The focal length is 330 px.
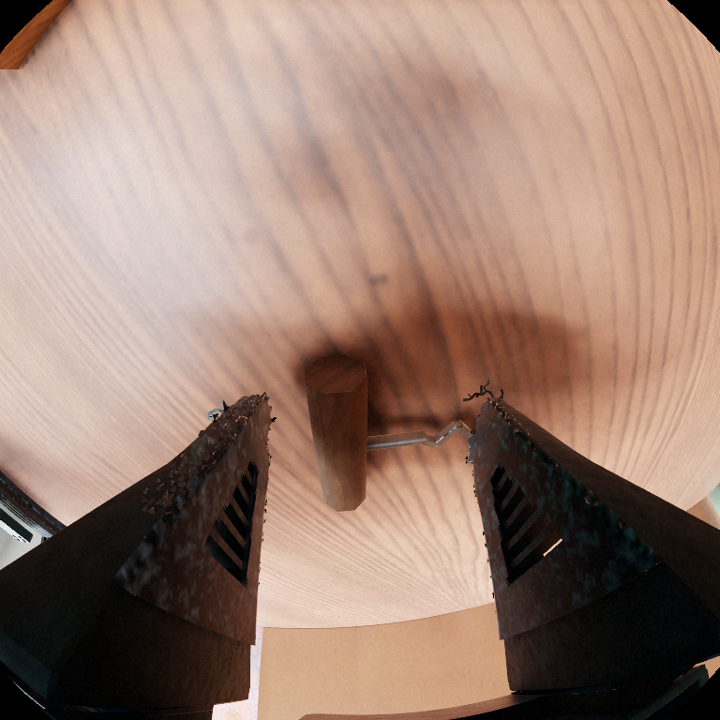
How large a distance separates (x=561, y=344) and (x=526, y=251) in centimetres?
3.6

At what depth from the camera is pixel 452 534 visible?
169 millimetres

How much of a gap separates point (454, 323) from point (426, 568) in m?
0.206

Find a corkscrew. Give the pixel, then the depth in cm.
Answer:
[344,478], 9.9 cm

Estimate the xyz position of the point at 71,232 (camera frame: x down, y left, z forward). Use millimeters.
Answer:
(-37, 84, 64)

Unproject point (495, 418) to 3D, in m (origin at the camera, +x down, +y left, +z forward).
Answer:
(0.014, -0.033, 0.073)

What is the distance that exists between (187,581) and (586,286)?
0.117 metres

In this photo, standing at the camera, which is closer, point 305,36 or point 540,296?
point 305,36

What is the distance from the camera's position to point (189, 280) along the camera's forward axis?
7.7cm

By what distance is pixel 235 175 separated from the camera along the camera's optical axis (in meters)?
0.062

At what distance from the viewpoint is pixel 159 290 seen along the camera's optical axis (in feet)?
0.254

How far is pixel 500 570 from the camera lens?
0.063m

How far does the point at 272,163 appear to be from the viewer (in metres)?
0.061

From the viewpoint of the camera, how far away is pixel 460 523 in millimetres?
160

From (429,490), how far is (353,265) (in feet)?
0.347

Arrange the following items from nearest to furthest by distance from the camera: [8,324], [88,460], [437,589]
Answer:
[8,324] < [88,460] < [437,589]

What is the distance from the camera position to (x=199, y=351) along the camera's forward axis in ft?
0.294

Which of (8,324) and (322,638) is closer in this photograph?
(8,324)
